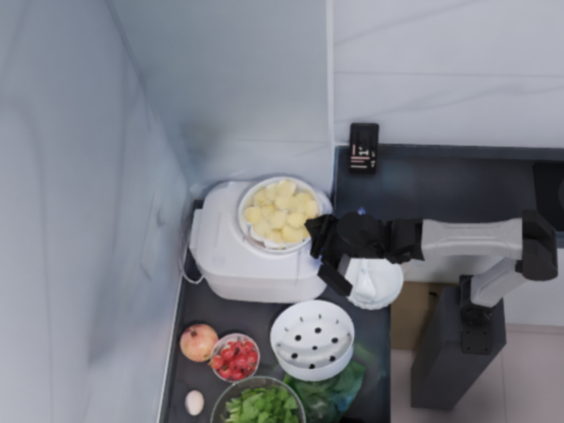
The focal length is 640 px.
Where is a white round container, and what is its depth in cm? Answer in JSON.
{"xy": [305, 316], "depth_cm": 155.6}
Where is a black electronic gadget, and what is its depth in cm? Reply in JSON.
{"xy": [365, 141], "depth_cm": 166.2}
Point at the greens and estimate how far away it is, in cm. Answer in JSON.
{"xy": [247, 421], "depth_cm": 137.7}
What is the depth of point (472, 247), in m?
1.177
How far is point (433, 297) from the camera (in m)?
1.948
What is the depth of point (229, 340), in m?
1.488
